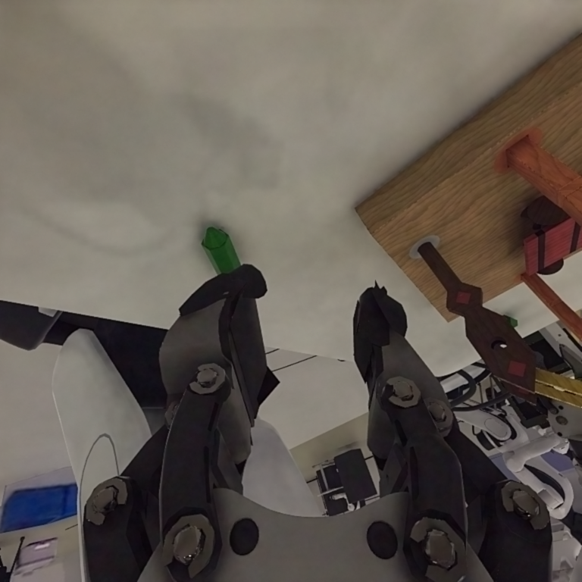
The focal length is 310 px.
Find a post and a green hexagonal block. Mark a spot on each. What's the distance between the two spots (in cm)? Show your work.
Post: at (511, 367), depth ≈ 17.6 cm
Green hexagonal block: at (218, 257), depth ≈ 19.8 cm
Offset across the image ≈ 18.2 cm
Depth offset = 19.8 − 17.6 = 2.2 cm
Distance = √(offset across the image² + depth offset²) = √(18.2² + 2.2²) = 18.3 cm
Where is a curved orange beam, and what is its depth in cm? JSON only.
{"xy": [545, 170], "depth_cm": 16.5}
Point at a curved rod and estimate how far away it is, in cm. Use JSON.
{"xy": [550, 392], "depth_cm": 24.5}
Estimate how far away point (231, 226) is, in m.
0.202
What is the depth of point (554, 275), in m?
0.440
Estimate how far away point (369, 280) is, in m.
0.304
